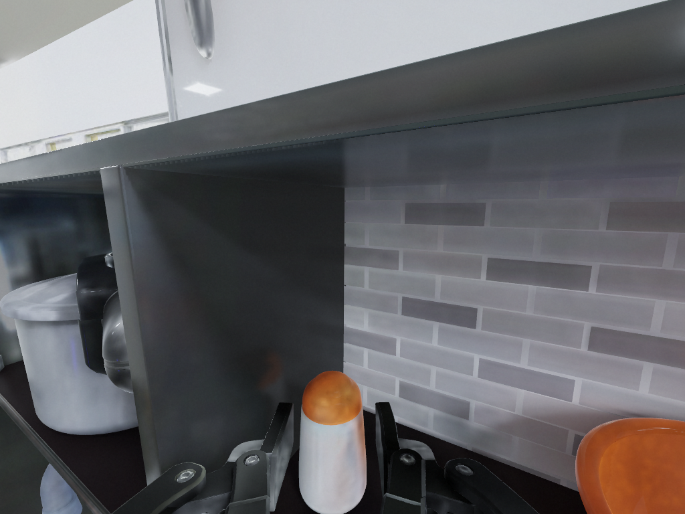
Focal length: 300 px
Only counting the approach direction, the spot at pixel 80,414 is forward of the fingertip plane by 1 in.
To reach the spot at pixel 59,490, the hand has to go left.
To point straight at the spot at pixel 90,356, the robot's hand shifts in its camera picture up.
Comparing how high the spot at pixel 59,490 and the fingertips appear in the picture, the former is lower.
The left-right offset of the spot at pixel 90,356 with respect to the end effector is 5 in to the left.
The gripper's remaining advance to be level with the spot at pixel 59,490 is 3 in.
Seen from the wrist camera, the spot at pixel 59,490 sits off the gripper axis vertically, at 4 in down.
